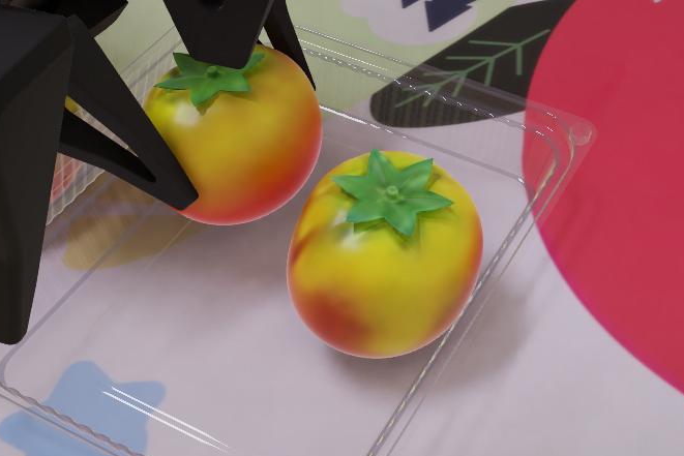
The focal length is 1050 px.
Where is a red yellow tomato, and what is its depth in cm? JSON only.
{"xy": [394, 283], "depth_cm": 34.4}
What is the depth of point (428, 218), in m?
0.35
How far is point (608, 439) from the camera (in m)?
0.35
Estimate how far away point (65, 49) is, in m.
0.13
